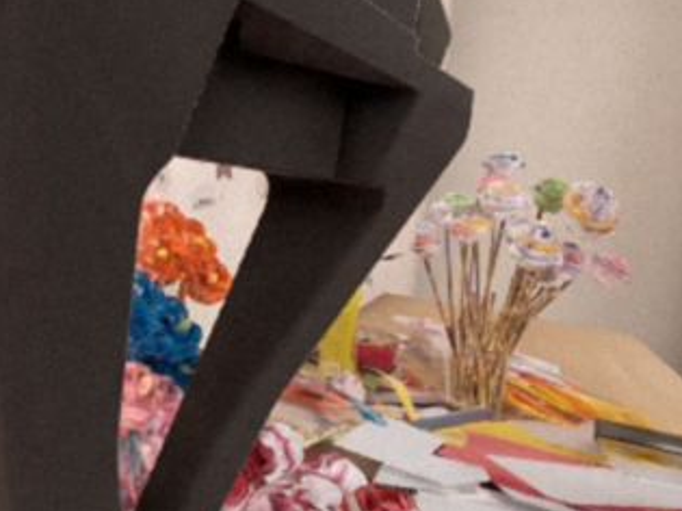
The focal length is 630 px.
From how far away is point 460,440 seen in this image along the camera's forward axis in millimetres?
553

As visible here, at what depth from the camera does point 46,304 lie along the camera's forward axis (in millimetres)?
39

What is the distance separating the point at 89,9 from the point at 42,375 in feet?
0.084

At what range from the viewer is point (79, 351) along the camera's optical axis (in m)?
0.044

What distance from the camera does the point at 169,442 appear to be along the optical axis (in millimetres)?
74

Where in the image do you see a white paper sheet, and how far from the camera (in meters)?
[598, 490], 0.491 meters

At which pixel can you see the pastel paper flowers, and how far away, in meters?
(490, 341), 0.763 meters

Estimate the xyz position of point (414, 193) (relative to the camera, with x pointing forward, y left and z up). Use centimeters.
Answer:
(7.8, -0.8, 0.8)

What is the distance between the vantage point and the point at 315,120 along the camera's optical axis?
0.213ft

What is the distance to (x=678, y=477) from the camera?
574 millimetres

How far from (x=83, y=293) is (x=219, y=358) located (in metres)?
0.035

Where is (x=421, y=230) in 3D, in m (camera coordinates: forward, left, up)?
(0.760, -0.087, 0.030)

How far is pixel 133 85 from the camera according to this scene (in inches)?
1.40

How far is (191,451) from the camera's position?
0.236ft
